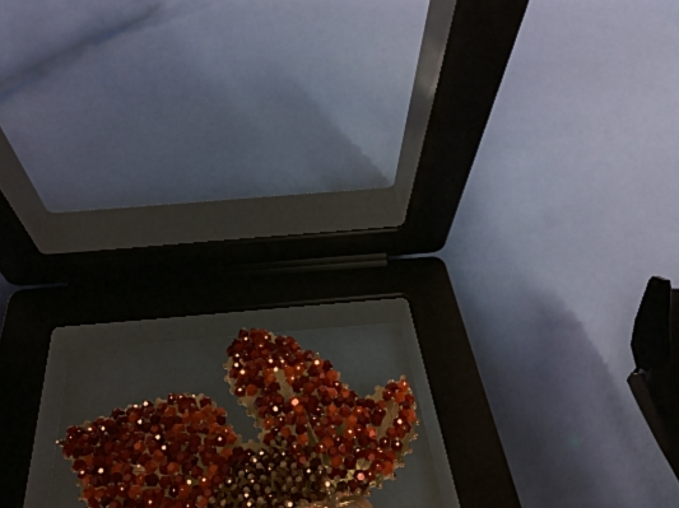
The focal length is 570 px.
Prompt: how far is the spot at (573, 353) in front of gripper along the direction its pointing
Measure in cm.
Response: 1.1 centimetres

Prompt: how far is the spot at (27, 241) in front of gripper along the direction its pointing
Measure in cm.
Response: 0.6 centimetres

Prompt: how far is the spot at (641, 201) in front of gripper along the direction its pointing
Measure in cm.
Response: 3.7 centimetres

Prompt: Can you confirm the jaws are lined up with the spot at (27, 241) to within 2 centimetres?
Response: no

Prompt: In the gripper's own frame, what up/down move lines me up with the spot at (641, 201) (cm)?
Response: up 1.1 centimetres

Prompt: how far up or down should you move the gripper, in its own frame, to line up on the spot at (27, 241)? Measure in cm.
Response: up 1.3 centimetres

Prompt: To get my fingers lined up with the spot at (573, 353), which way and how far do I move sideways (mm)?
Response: right 44 millimetres

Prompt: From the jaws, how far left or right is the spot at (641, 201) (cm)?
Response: right 6.7 centimetres

